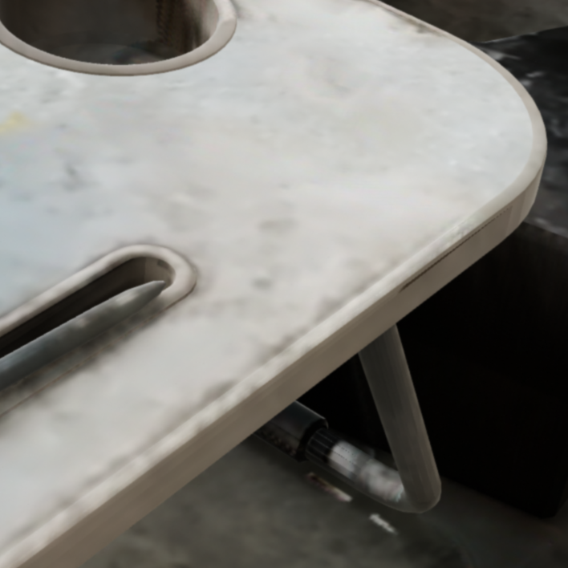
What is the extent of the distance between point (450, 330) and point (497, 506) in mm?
90

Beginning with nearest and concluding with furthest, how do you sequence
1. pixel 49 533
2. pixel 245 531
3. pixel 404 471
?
1. pixel 49 533
2. pixel 404 471
3. pixel 245 531

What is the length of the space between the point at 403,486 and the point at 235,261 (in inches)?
10.71

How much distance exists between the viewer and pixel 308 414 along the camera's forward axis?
0.68 meters

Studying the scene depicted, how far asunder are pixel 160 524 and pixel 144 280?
11.00 inches

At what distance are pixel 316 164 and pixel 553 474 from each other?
0.905 ft

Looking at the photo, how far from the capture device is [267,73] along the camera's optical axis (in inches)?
18.23

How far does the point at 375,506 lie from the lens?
0.67 meters

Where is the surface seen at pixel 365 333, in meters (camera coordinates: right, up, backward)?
(0.020, -0.012, -0.385)

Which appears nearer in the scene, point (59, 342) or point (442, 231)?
point (59, 342)

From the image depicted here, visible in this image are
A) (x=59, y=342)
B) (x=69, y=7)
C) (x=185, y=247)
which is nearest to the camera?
(x=59, y=342)

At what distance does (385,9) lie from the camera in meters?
0.50

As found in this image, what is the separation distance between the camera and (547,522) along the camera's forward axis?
0.67 m

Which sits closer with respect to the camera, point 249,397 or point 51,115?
point 249,397

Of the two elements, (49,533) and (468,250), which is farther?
(468,250)

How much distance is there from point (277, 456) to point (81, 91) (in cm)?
28.3

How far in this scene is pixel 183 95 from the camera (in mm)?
448

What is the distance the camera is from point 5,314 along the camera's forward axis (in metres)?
0.36

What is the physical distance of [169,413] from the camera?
0.34m

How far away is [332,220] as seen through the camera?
0.41m

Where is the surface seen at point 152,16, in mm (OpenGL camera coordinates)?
(-43, 88, -518)

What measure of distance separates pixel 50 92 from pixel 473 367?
0.870 feet

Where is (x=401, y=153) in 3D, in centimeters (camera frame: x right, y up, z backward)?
(3.3, 3.6, -43.6)
